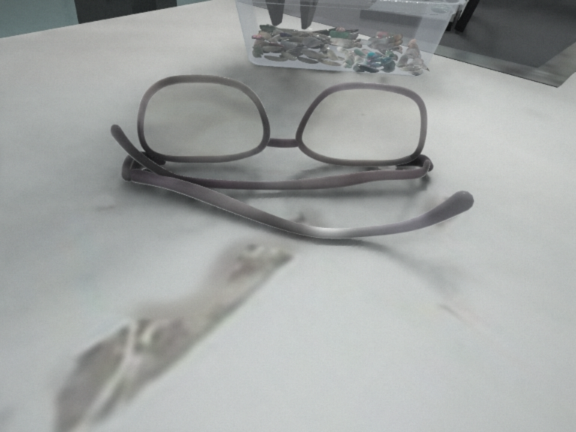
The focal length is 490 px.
In this picture, how far from the camera is the eyeglasses at x=397, y=127? [cm] A rough figure will do. Answer in JSON.
Answer:
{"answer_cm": 23}
I need to know if point x=459, y=296 is closer than 30 centimeters to the camera. Answer in JSON.
Answer:
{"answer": true}
Need depth of point x=492, y=122 from the camera. [cm] A rough figure will do. Answer in JSON.
Answer:
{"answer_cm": 30}
In this picture, how far from the camera is point x=269, y=156? [cm] A rough figure will do. Answer in JSON.
Answer:
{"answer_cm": 25}
How far is point x=269, y=156 located from the eyeglasses at x=397, y=127? [cm] A rough figure will do. Answer in JSON.
Answer:
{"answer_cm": 7}
